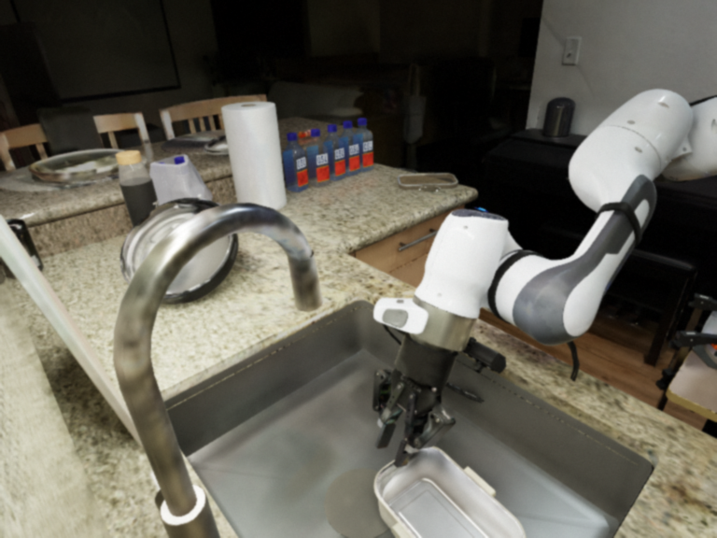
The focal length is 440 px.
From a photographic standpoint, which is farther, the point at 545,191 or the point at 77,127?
the point at 545,191

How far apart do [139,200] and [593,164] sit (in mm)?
927

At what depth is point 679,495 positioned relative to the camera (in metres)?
0.481

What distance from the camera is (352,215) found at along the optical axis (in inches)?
48.29

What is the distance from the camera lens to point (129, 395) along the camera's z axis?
0.955ft

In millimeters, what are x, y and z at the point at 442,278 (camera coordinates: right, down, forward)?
(103, 12, 547)

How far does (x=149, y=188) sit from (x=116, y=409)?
65.5 cm

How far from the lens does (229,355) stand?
71.9 cm

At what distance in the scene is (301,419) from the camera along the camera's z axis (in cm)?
78.6

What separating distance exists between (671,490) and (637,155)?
409mm

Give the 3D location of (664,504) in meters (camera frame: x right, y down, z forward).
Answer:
(0.327, 0.252, 0.473)

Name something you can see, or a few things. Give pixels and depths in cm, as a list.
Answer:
- lunch box lid (412, 184): 138.4 cm
- piano bench (658, 260): 168.6 cm
- white paper towel roll (253, 184): 122.3 cm

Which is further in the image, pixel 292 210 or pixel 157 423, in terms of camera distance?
pixel 292 210

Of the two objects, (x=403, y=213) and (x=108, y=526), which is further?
(x=403, y=213)

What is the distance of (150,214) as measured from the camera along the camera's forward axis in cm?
92.9

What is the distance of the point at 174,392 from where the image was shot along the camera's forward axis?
66.9 centimetres

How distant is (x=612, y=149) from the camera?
0.598 meters

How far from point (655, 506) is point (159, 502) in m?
0.506
